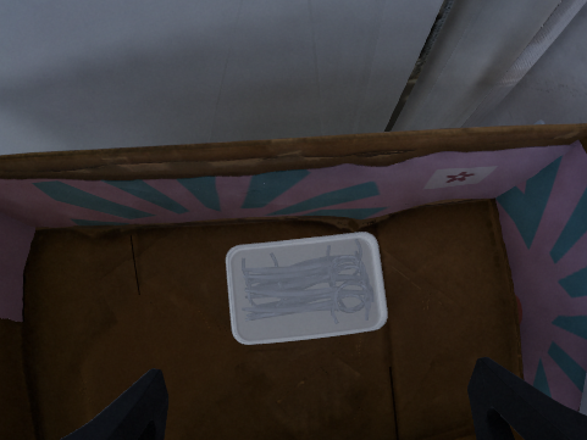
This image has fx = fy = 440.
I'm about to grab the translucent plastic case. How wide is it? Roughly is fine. 0.05 metres
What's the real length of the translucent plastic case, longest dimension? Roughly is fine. 0.08 metres
